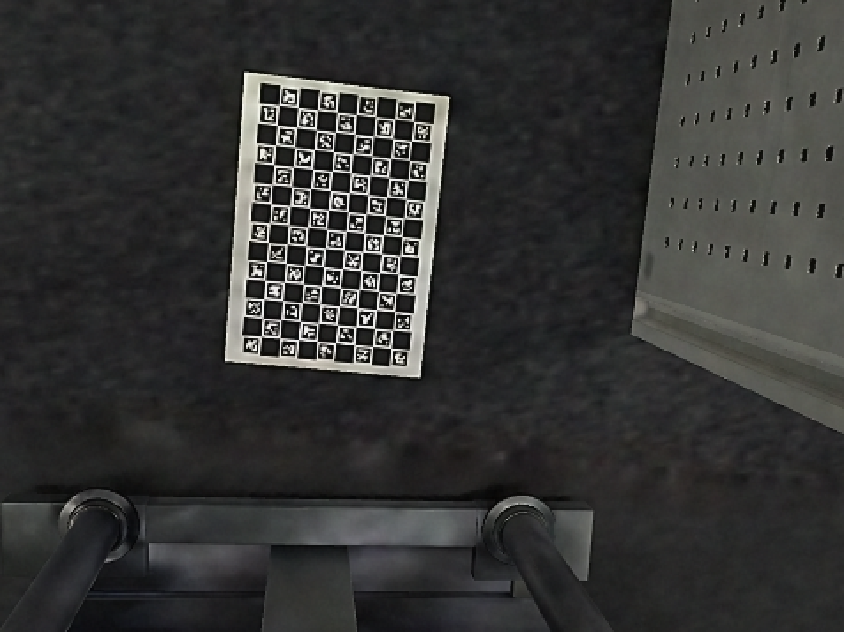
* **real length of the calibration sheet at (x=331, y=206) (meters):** 0.296
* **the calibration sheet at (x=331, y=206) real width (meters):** 0.209
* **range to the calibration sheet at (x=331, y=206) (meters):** 1.099
